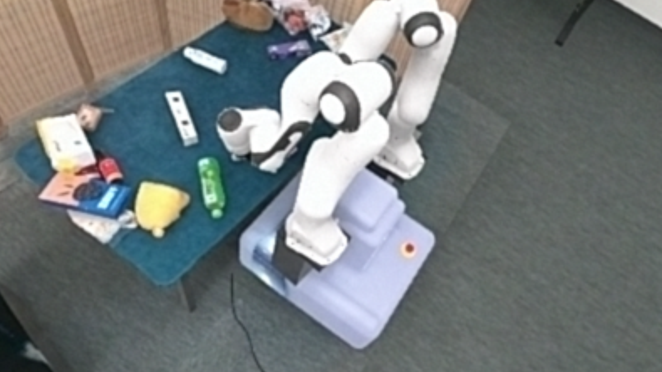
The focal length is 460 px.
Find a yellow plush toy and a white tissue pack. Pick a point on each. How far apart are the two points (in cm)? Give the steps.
Yellow plush toy: pixel (156, 198), depth ≈ 145.5 cm
White tissue pack: pixel (64, 144), depth ≈ 147.0 cm
Difference across the image ≈ 35.0 cm
Depth difference = 147.0 - 145.5 = 1.5 cm
Straight-line distance = sqrt(difference across the image^2 + depth difference^2) = sqrt(35.0^2 + 1.5^2) = 35.0 cm
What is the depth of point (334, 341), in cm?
220.4
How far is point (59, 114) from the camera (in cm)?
244.9
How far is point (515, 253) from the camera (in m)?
2.671
